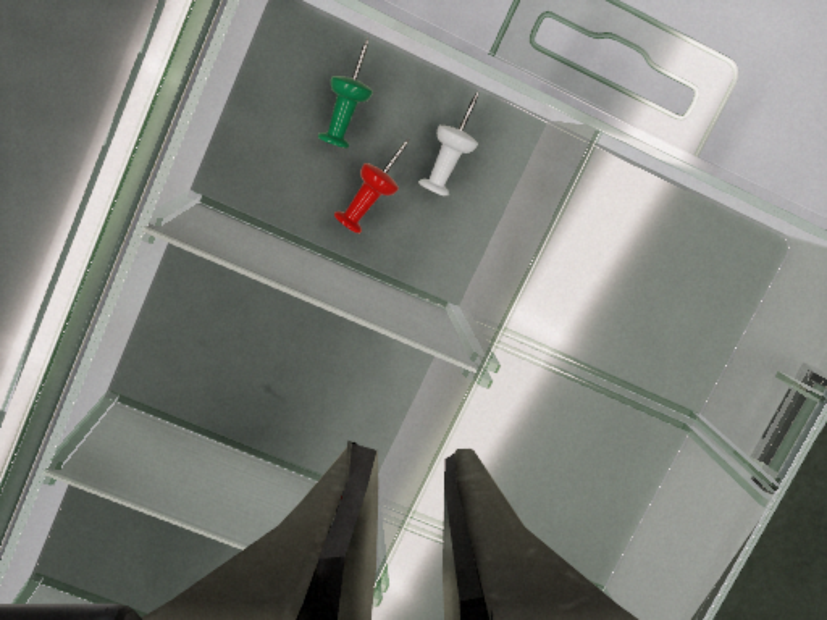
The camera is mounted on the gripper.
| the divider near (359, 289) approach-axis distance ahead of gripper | 4.5 cm. |
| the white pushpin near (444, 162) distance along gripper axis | 6.8 cm. |
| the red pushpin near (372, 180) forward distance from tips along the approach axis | 6.3 cm. |
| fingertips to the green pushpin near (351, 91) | 7.5 cm. |
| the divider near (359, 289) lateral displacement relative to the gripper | 1.1 cm left. |
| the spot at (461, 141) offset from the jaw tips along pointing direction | 6.9 cm. |
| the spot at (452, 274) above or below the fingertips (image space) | Above. |
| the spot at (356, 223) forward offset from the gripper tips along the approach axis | 6.1 cm. |
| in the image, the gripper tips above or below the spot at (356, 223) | Below. |
